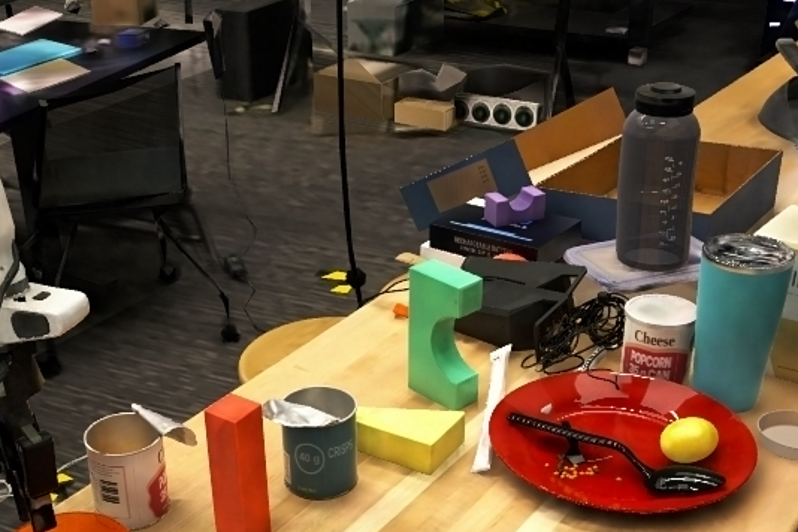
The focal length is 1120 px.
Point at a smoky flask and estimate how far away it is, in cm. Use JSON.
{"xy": [661, 108], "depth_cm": 128.5}
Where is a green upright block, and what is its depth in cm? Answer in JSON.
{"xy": [453, 378], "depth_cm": 122.4}
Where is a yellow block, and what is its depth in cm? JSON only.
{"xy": [402, 441], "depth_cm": 113.2}
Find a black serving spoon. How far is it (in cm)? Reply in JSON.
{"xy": [698, 477], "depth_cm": 105.4}
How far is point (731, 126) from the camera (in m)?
2.056
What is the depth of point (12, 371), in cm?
94.4
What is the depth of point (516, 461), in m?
1.112
